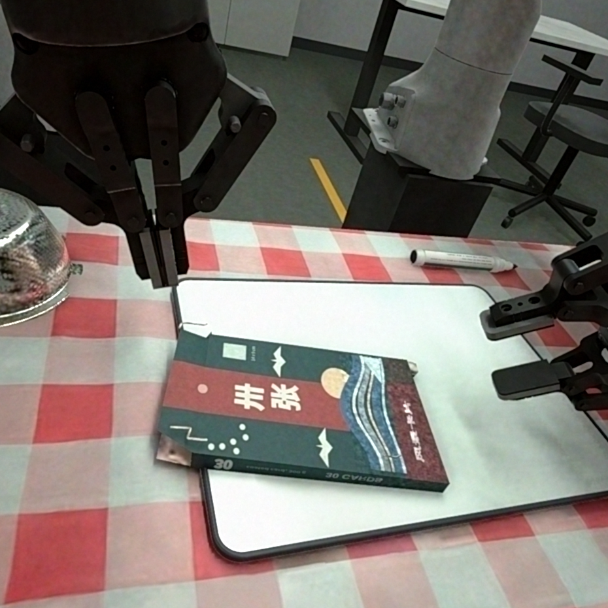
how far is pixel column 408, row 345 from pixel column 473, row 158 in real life They're about 0.422 metres apart.
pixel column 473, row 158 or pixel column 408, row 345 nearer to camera The nearer one is pixel column 408, row 345.
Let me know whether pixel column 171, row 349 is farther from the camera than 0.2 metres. Yes.
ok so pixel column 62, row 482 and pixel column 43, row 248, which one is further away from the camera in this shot Pixel column 43, row 248, I'd say.
